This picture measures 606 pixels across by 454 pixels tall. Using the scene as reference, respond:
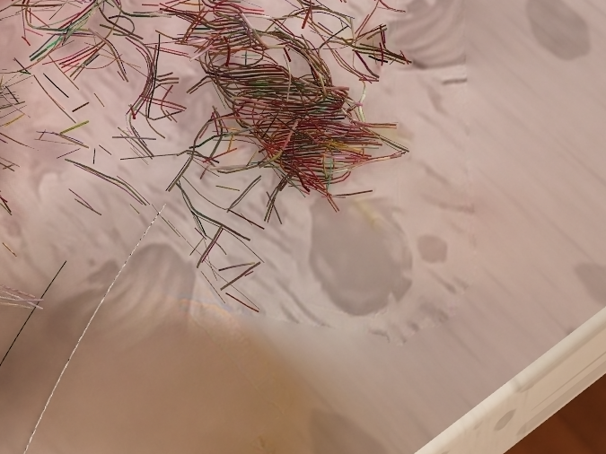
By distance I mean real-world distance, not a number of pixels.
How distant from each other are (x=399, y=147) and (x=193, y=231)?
0.11 metres

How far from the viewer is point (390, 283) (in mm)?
608

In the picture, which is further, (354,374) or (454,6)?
(454,6)

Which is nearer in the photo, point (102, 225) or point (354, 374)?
point (354, 374)

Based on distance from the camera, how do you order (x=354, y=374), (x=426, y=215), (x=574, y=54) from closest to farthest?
(x=354, y=374)
(x=426, y=215)
(x=574, y=54)

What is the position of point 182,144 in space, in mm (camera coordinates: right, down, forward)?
(-59, -40, 651)

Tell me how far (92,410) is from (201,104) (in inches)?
6.68

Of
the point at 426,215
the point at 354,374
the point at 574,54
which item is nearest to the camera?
the point at 354,374

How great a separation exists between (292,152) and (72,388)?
0.514ft

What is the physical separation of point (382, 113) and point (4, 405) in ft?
0.75

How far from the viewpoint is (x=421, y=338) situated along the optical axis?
0.59m

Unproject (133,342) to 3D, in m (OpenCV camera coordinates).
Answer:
(-0.076, 0.052, 0.597)

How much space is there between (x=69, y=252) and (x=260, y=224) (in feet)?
0.30

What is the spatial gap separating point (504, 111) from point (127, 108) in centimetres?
18.7

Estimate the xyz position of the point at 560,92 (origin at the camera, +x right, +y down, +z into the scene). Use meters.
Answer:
(0.127, -0.066, 0.660)

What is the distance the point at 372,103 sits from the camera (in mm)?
661

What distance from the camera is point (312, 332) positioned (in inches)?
23.47

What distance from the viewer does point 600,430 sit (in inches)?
35.12

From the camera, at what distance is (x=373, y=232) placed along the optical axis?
62.2 centimetres

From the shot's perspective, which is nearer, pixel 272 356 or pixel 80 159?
pixel 272 356

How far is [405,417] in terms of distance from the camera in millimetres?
574

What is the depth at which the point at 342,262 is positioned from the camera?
0.61 m

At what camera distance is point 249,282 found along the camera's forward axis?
61.1 centimetres
